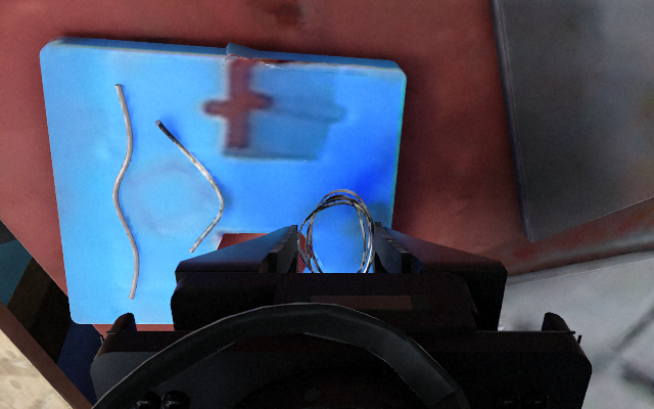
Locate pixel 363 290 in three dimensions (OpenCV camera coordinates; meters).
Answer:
(0.008, 0.020, 0.122)

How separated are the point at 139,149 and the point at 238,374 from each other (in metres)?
0.129

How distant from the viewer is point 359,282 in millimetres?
125

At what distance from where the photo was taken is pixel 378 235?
0.184 metres

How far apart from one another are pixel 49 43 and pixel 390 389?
0.552 ft

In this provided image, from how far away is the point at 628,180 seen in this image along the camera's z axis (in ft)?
0.862

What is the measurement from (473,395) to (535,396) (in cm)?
1.2

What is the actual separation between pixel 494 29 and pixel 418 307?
5.93 inches

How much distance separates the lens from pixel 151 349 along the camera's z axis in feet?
0.351

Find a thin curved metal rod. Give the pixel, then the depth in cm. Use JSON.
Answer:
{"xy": [134, 286], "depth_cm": 24.2}

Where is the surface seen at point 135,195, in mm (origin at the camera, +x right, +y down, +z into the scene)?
(-79, -4, 221)

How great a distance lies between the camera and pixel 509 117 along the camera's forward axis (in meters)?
0.241

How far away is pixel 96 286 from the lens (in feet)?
0.794

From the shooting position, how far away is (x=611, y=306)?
31.5cm

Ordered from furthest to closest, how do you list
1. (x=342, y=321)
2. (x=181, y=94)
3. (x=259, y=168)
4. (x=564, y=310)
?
1. (x=564, y=310)
2. (x=259, y=168)
3. (x=181, y=94)
4. (x=342, y=321)

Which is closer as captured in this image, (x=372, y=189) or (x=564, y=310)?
(x=372, y=189)

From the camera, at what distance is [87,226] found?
0.738ft

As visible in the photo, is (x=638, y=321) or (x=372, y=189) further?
(x=638, y=321)
